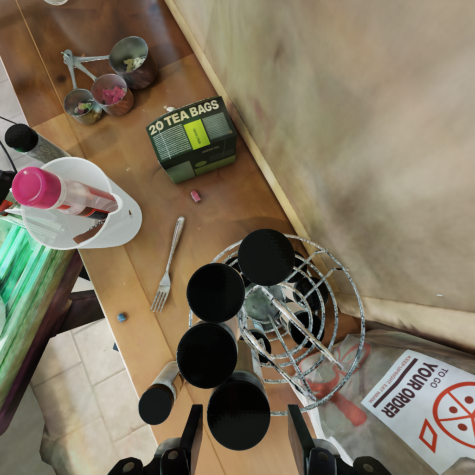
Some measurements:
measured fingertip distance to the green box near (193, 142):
35.0 centimetres
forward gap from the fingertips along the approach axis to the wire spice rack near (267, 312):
22.2 centimetres
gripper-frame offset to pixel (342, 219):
right by 12.0 centimetres, up by 15.9 centimetres, forward by 8.3 centimetres
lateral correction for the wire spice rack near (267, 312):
right
